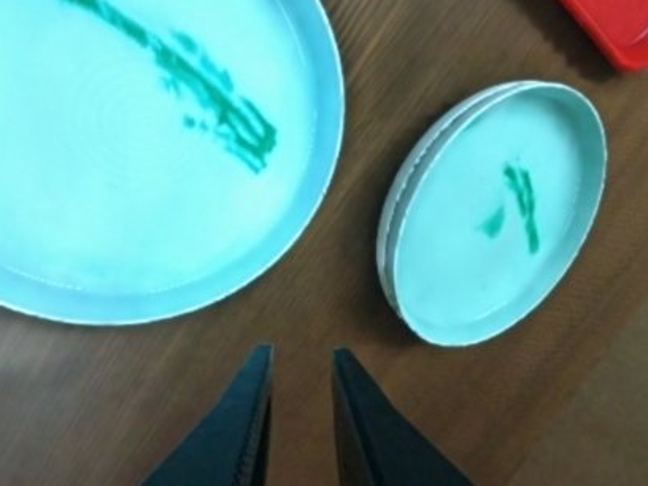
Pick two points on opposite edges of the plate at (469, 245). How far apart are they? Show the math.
Actual span ≈ 18.6 cm
Opposite edges: (418, 334), (571, 89)
Span in pixels = √((571 - 418)² + (334 - 89)²) = 289 px
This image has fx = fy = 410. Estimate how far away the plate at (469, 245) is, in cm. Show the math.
Depth = focal length · actual span / span in pixels = 410 · 18.6 / 289 = 26.4 cm
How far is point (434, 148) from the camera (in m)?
0.226
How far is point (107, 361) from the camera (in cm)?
22.4
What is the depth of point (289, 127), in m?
0.212
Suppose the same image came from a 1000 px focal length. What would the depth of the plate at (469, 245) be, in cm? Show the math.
Depth = focal length · actual span / span in pixels = 1000 · 18.6 / 289 = 64.4 cm
